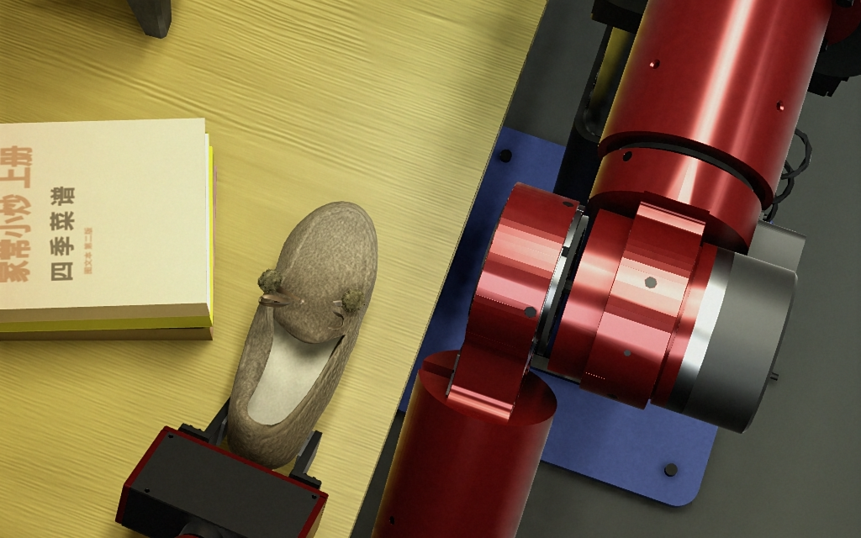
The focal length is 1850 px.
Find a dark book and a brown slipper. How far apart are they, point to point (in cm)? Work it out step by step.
Dark book: at (192, 335), depth ≈ 165.8 cm
Brown slipper: at (341, 241), depth ≈ 161.8 cm
Gap in the image plane ≈ 15.9 cm
Depth gap = 165.8 − 161.8 = 4.0 cm
Straight-line distance = √(gap in the image plane² + depth gap²) = √(15.9² + 4.0²) = 16.4 cm
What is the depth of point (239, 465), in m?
1.523
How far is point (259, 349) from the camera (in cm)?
157.8
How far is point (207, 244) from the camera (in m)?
1.615
